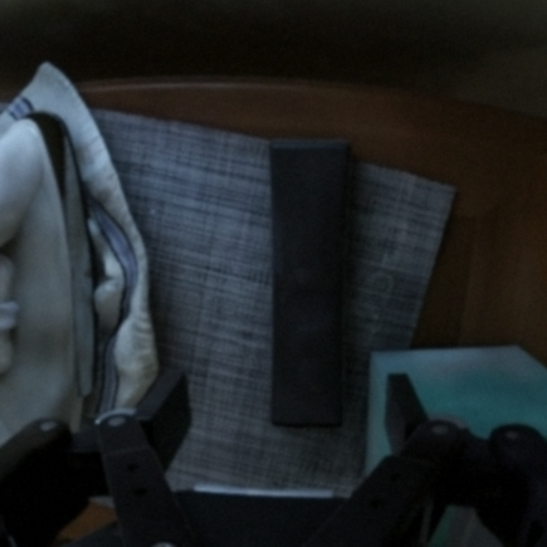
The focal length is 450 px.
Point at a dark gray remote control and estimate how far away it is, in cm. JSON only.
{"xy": [320, 325], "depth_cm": 28.5}
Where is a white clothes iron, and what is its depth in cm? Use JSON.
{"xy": [29, 276], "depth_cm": 24.4}
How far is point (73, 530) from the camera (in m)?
0.359
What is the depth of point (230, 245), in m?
0.298
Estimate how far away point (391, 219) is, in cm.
29.2
